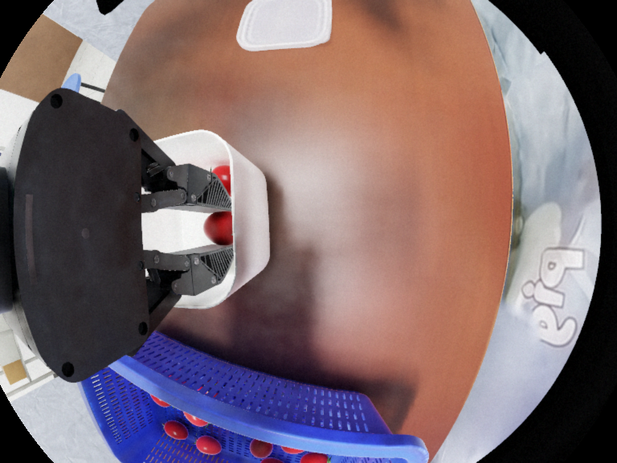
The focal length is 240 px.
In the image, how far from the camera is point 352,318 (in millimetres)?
218

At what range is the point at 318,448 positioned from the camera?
0.353 feet

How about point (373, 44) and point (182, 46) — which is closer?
point (373, 44)

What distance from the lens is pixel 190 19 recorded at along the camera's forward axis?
8.94 inches

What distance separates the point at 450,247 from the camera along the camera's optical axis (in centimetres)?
20.6

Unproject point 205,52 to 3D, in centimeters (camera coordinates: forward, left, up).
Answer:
(22.5, 13.4, 23.1)

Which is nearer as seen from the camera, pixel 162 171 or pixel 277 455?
pixel 162 171

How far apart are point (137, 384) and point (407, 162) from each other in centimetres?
30.1

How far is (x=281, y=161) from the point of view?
0.220 meters

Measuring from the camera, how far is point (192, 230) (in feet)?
0.739

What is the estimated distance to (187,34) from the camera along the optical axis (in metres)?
0.228

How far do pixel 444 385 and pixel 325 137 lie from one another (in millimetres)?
311

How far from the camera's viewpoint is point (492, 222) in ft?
0.657

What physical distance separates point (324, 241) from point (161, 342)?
20.9cm

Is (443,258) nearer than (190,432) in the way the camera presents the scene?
Yes

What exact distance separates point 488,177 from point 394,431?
1.074ft

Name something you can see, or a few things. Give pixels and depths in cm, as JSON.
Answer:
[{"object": "red grape tomato", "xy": [202, 442], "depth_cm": 20.9}]

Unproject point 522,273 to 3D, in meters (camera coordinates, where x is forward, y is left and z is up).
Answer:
(0.189, -0.243, -0.048)
